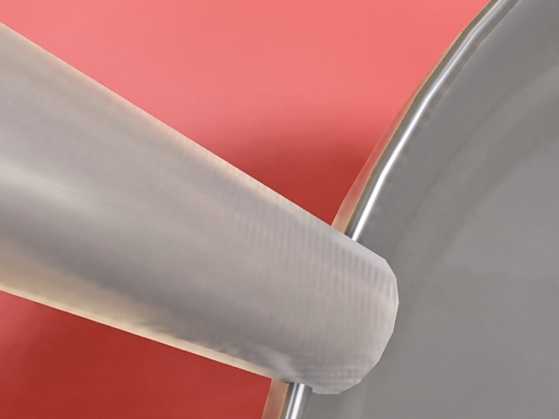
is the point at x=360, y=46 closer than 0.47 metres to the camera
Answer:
yep
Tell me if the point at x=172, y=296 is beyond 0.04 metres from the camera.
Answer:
yep
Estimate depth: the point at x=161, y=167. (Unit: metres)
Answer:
approx. 0.077 metres
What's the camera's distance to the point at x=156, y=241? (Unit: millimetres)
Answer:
approx. 76 millimetres
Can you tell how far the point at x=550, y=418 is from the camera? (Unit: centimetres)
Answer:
approx. 16.8 centimetres
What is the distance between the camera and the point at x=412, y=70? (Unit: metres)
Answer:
approx. 0.295 metres
